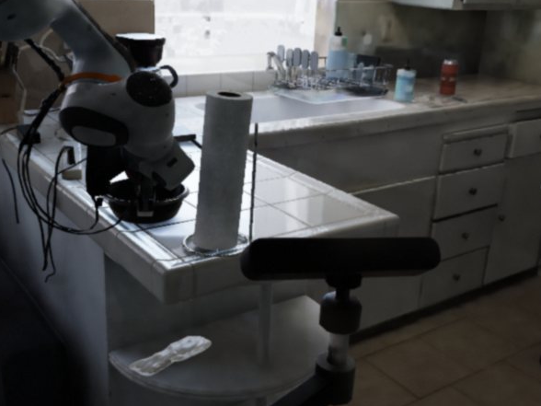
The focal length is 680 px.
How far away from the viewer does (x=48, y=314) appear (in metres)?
1.89

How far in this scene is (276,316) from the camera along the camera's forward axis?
1.69 metres

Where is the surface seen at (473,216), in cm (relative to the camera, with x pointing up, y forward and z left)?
(-5.9, 293.3, -87.2)

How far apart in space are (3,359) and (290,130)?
1.12m

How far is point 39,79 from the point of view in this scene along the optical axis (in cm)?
229.9

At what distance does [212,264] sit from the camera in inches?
47.79

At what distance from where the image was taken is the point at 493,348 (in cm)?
276.9

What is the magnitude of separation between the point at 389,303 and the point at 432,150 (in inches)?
25.27

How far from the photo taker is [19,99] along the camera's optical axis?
89.87 inches

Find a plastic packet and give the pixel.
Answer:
[173,353]

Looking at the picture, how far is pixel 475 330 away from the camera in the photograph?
2904 millimetres

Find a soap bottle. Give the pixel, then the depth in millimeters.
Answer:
[332, 63], 2810 millimeters

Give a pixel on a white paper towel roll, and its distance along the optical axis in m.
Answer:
(227, 156), 1.195 m

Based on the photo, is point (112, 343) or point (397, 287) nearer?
point (112, 343)

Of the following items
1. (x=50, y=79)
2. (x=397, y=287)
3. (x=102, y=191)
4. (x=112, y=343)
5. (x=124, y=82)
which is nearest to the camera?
(x=124, y=82)

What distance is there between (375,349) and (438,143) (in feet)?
2.80

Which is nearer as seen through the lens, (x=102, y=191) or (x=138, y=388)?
(x=102, y=191)

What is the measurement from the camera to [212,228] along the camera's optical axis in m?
1.24

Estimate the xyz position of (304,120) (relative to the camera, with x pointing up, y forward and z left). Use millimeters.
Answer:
(284, 2346, -115)

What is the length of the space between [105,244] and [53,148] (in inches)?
23.93

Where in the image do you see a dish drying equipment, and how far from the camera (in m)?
(311, 91), 2.791 m
